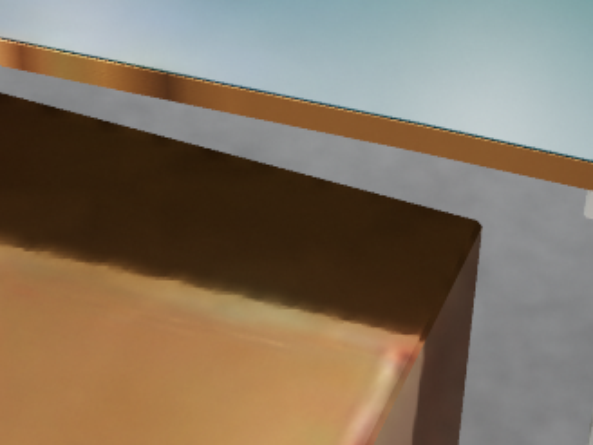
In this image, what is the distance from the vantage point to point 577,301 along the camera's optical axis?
7.559 ft

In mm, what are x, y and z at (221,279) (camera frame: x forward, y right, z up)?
(1523, -58, -44)

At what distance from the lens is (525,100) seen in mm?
1403

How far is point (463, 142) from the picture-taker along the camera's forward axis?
1.378 meters

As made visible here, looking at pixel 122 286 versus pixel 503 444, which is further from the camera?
pixel 503 444

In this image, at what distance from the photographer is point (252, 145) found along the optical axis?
2513 mm

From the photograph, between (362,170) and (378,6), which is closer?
(378,6)

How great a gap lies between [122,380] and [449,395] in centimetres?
32.8

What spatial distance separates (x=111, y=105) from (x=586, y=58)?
1.216m

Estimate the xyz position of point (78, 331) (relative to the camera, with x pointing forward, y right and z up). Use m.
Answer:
(1.475, -0.164, -0.082)

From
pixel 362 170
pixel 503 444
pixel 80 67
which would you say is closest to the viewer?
pixel 80 67

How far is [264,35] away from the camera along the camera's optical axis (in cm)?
145.7

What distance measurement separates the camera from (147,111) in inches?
100.90

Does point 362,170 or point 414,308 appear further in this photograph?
point 362,170

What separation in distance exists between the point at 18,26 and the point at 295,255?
0.924 ft

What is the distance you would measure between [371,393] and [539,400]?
781mm

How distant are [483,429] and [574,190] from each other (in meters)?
0.435

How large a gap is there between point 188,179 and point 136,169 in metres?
0.046

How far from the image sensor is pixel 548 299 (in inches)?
90.76

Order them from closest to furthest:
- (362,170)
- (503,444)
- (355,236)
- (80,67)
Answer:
(80,67), (355,236), (503,444), (362,170)

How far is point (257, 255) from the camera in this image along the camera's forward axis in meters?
1.544

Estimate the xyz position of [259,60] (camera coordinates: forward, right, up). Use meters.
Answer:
(1.433, -0.027, 0.118)

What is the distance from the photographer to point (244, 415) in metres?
1.414
